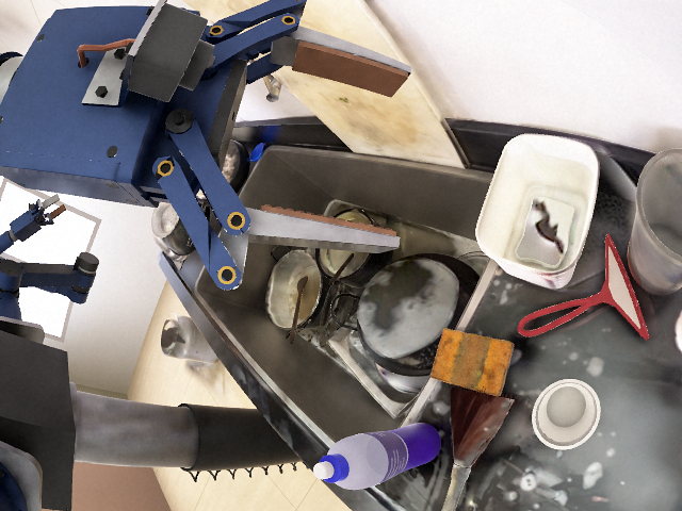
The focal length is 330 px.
Which of the brown bristle brush at [468, 426] and the purple dish soap bottle at [360, 450] is the camera farther from? Answer: The brown bristle brush
Which of the red squeegee at [619, 295] and the white plastic tub at [577, 186] is the camera farther from? Answer: The white plastic tub
Which of the point at [383, 348] and the white plastic cup at [577, 414] is the camera farther from? Answer: The point at [383, 348]
Which of the point at [268, 452] and the point at [551, 199] is the camera farther from? Answer: The point at [268, 452]
Which of the point at [286, 54] and the point at [276, 190] is the camera farther from? Answer: The point at [276, 190]
